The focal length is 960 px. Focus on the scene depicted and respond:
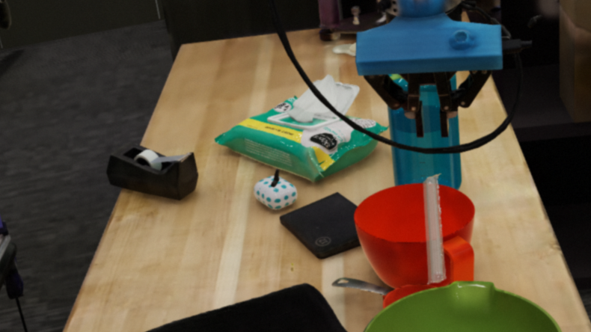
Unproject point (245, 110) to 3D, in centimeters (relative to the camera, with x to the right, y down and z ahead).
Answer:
(-8.7, -9.8, 168.1)

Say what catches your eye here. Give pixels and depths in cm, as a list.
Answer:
- black flat case [322, 229]: 124.8 cm
- green bowl [511, 326]: 95.3 cm
- black tape dispenser [153, 167]: 142.1 cm
- long clear plastic strip [432, 220]: 107.9 cm

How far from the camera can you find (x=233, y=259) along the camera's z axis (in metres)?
1.24

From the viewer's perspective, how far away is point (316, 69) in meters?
1.81

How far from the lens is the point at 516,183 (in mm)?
1325

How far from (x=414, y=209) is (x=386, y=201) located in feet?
0.13

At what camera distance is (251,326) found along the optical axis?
1.05 metres

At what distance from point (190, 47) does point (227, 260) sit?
2.892 feet

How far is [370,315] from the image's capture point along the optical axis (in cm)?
109.4

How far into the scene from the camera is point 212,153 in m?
1.54

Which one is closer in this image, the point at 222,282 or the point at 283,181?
the point at 222,282

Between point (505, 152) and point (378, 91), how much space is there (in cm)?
43.9

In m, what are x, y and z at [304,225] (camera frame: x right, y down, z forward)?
(0.011, 0.078, 1.266)

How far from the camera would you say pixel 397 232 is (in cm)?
120.2

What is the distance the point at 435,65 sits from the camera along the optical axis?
0.90 m

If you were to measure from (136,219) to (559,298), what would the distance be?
1.978 feet

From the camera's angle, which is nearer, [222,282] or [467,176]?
[222,282]

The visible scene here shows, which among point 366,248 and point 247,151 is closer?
point 366,248
